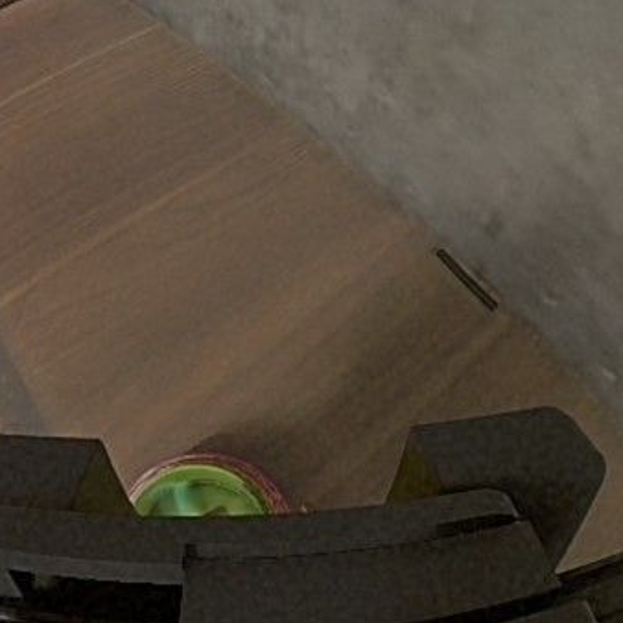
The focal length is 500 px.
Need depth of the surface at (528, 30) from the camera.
15.1 centimeters
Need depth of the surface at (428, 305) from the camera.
25.2 centimeters
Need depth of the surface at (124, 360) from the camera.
22.6 centimeters
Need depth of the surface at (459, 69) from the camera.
18.7 centimeters
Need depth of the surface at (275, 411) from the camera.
22.1 centimeters
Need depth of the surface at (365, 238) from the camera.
26.7 centimeters
